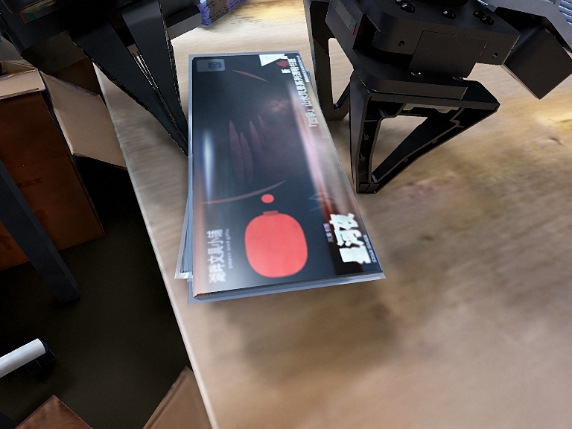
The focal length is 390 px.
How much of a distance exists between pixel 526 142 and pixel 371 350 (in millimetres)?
204

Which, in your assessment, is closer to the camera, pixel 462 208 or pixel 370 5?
pixel 370 5

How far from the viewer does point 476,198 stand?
23.3cm

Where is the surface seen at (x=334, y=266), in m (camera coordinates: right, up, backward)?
(0.019, -0.021, -0.157)

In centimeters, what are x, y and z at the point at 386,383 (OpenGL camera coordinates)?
(4.0, -6.8, -15.7)

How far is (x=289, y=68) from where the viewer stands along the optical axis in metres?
0.264

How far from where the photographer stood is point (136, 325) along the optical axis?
0.945 m

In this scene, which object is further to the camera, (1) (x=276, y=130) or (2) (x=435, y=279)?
(1) (x=276, y=130)

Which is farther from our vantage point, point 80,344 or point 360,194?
point 80,344

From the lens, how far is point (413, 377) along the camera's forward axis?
15.9cm

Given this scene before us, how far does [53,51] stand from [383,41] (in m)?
0.167

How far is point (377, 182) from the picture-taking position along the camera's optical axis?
0.729 feet

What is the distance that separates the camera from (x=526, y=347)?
170 mm

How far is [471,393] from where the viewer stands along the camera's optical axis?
6.13 inches

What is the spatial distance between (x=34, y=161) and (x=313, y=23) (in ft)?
2.832

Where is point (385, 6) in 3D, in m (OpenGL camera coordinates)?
(0.039, 0.081, -0.152)

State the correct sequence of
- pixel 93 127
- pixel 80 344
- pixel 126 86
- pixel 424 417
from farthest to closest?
pixel 93 127, pixel 80 344, pixel 126 86, pixel 424 417

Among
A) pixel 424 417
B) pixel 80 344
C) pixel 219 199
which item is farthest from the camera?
pixel 80 344

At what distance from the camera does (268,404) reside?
150mm

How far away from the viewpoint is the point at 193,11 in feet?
0.817

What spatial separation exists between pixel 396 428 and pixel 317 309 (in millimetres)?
56

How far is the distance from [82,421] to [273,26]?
39.4cm

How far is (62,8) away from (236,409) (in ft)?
0.651
